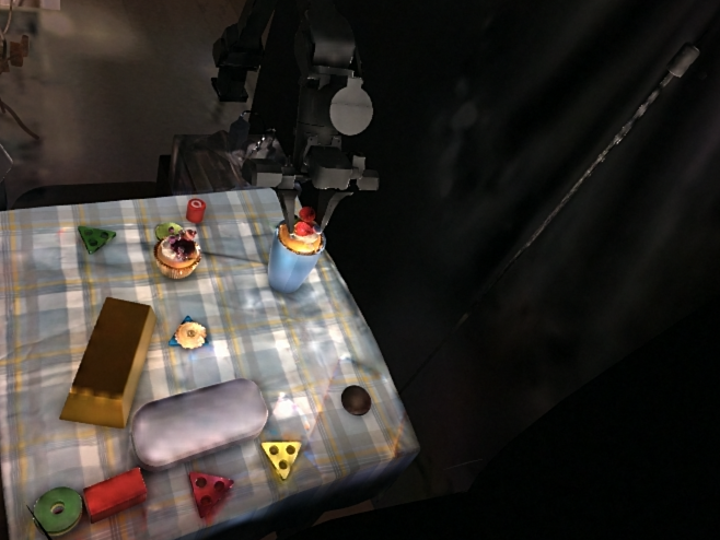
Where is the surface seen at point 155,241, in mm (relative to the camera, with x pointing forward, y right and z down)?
(873, -317, -45)

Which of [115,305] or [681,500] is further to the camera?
[115,305]

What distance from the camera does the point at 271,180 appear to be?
2.411 ft

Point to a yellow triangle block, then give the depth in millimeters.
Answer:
(289, 458), 723 millimeters

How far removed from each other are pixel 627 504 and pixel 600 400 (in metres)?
0.083

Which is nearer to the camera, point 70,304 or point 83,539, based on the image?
point 83,539

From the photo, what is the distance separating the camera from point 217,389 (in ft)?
2.342

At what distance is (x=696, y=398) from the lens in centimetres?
41.0

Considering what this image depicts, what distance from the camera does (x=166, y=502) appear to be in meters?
0.648

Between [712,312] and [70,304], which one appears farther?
[70,304]

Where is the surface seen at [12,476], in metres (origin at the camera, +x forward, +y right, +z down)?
(0.612, -0.375, 0.222)

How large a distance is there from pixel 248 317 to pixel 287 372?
0.339ft

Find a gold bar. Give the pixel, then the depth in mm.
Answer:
[93,399], 652 mm

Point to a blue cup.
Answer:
(297, 270)

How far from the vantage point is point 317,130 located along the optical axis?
29.17 inches

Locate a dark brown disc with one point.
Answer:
[356,398]

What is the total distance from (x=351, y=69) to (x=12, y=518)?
646 mm

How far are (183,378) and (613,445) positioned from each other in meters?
0.520

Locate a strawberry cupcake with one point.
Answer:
(309, 241)

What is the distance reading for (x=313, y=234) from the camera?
0.812 metres

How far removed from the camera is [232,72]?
1116 millimetres

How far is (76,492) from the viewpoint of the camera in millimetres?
595

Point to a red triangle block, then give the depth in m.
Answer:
(207,489), 0.666 m
